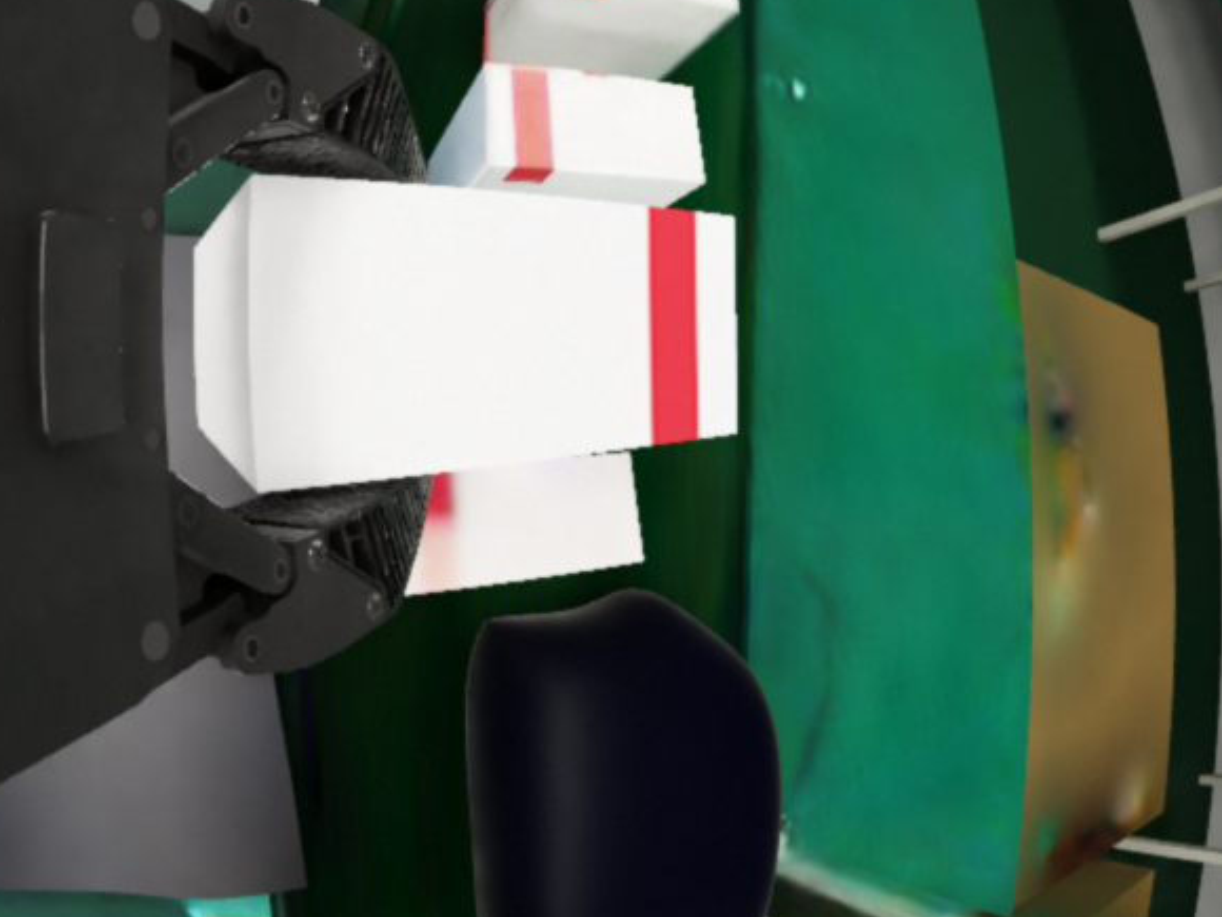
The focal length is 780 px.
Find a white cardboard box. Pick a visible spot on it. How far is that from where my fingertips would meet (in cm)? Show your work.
Where the fingertips would meet: pixel (424, 331), depth ~ 19.8 cm
White cardboard box: pixel (574, 361), depth ~ 18.2 cm
Ahead = object depth - fingertip depth = 18.2 - 19.8 = -1.6 cm
Right of the fingertips ~ 4.4 cm
Down from the fingertips ~ 0.8 cm
Straight-line distance = sqrt(ahead**2 + right**2 + down**2) = sqrt((-1.6)**2 + 4.4**2 + 0.8**2) = 4.7 cm
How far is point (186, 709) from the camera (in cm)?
32.2
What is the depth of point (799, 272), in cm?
64.2
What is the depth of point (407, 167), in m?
0.163
